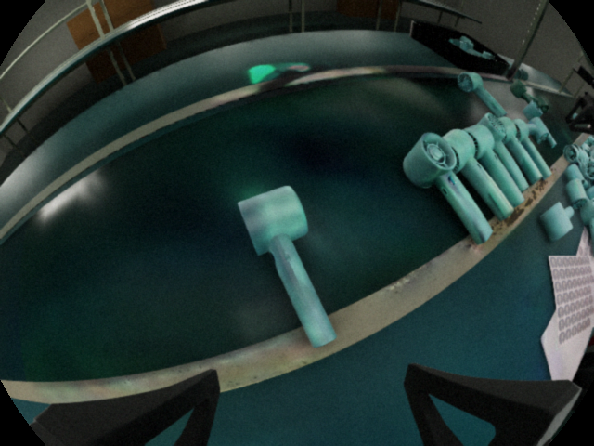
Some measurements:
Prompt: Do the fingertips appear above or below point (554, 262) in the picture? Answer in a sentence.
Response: The fingertips appear below point (554, 262) in the picture.

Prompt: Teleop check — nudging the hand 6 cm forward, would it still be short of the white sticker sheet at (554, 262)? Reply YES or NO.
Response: YES

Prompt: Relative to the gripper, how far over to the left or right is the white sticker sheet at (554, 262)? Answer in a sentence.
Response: Relative to the jaws, the side-to-side position of the white sticker sheet at (554, 262) is 42.6 cm to the right.

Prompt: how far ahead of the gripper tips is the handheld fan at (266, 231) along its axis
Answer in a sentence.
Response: The remaining forward travel before the fingers are even with the handheld fan at (266, 231) is 11.2 cm.

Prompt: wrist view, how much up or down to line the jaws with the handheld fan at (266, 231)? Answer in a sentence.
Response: Looking through the wrist camera, the vertical separation between the gripper's forward line and the handheld fan at (266, 231) is 6.1 cm up.

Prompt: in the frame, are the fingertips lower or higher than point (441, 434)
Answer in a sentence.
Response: In the frame, the fingertips appear higher than point (441, 434).

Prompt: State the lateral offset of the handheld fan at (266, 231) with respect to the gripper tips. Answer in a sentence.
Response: Seen from the wrist camera, the handheld fan at (266, 231) is offset from the fingertips by 3.4 cm to the left.

